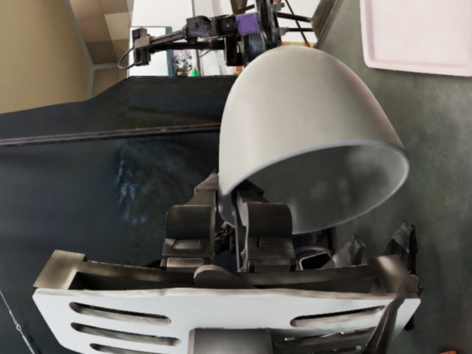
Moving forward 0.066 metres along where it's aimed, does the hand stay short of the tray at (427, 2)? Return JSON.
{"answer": true}
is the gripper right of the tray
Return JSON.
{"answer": false}
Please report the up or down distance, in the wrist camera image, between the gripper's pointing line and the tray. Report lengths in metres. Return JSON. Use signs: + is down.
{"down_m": -0.153}
